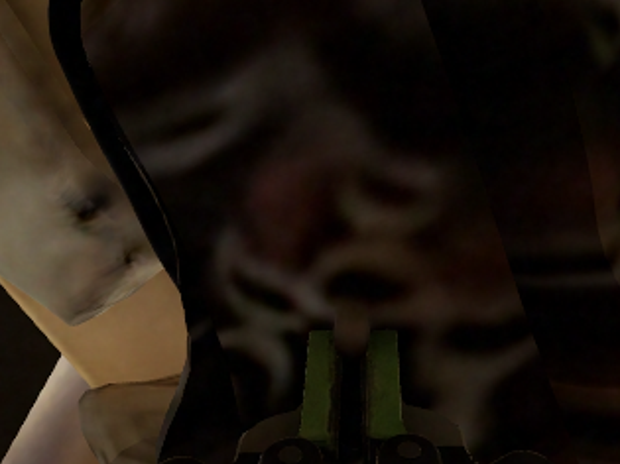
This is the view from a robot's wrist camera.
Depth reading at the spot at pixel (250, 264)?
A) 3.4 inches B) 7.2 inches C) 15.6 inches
B
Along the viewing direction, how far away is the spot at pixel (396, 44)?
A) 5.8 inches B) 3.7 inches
A
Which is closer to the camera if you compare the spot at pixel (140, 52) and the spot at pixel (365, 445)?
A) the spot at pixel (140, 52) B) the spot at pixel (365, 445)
B
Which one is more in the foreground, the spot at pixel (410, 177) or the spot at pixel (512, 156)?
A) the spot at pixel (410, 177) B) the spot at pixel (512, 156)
A
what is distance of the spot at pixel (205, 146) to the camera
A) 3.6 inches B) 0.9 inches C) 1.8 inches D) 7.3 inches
D
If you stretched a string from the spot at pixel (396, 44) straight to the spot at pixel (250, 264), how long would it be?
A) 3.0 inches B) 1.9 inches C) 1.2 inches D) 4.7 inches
A
